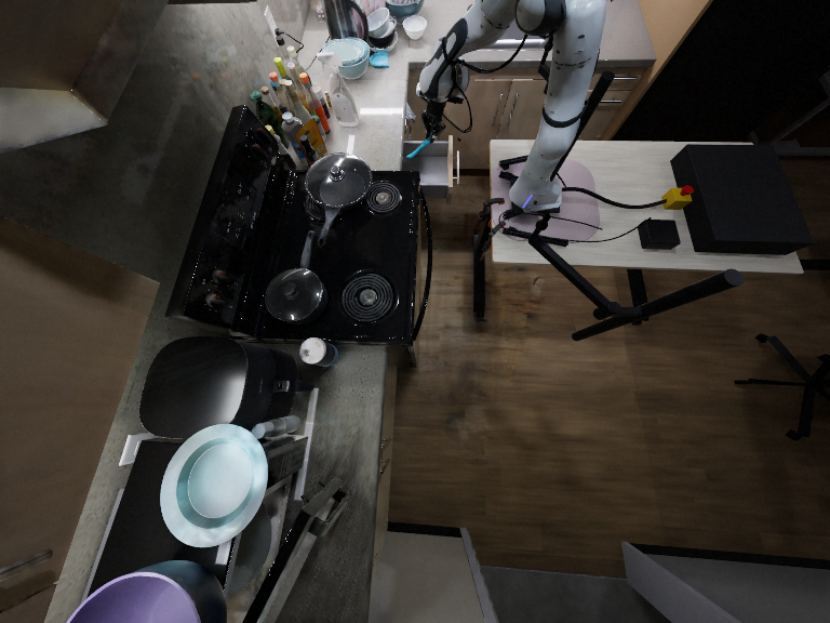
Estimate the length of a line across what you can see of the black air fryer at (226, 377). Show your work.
Actual size: about 22.1 cm
Endpoints: (226, 337), (226, 423)
Apparent size = 423 - 337 = 86 px
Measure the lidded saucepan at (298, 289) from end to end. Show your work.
Actual size: about 19.0 cm
Endpoints: (273, 315), (314, 274)
Apparent size = sqrt((314 - 273)^2 + (315 - 274)^2) = 58 px
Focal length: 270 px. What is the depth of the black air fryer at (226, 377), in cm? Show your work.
Depth = focal length * actual size / apparent size = 270 * 22.1 / 86 = 69.4 cm
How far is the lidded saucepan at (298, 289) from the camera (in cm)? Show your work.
Depth = focal length * actual size / apparent size = 270 * 19.0 / 58 = 88.4 cm
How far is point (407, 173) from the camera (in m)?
1.17
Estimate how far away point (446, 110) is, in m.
1.73
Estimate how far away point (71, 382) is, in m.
0.35
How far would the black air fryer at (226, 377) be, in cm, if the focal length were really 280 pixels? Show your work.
Depth = focal length * actual size / apparent size = 280 * 22.1 / 86 = 72.0 cm
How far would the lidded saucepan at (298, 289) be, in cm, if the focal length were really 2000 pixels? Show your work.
Depth = focal length * actual size / apparent size = 2000 * 19.0 / 58 = 655.2 cm
